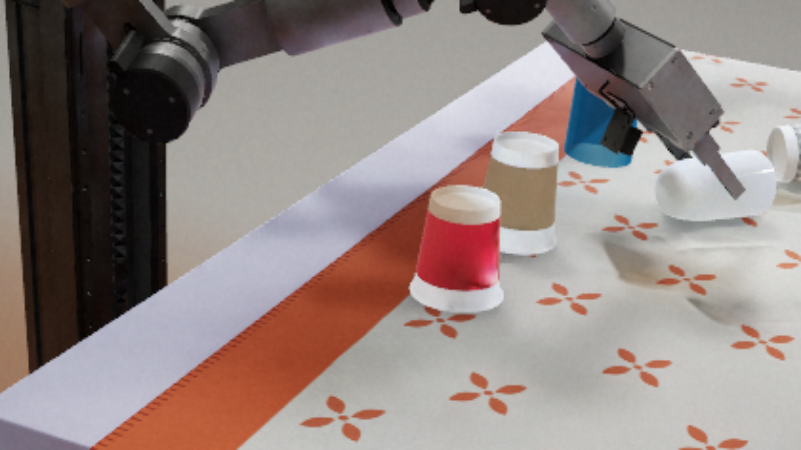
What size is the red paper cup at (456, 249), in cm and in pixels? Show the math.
True size ~ 10.0 cm
Opposite edges: (456, 185), (456, 312)
Size in the image = 312 - 185 = 127 px
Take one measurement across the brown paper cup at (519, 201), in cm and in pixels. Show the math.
True size ~ 10.5 cm
Opposite edges: (518, 253), (521, 131)
Size in the image = sqrt((521 - 518)**2 + (253 - 131)**2) = 122 px
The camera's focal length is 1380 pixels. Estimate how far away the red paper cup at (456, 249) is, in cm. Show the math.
Distance = focal length * true size / size in the image = 1380 * 10.0 / 127 = 108.7 cm
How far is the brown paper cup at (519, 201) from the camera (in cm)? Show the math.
Distance = focal length * true size / size in the image = 1380 * 10.5 / 122 = 118.8 cm
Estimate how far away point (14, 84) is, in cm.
146.9
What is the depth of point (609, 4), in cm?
108.9
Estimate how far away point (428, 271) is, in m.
1.05
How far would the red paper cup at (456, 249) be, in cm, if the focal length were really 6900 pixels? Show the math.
Distance = focal length * true size / size in the image = 6900 * 10.0 / 127 = 543.3 cm
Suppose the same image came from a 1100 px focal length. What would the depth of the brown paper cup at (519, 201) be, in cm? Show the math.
Distance = focal length * true size / size in the image = 1100 * 10.5 / 122 = 94.7 cm
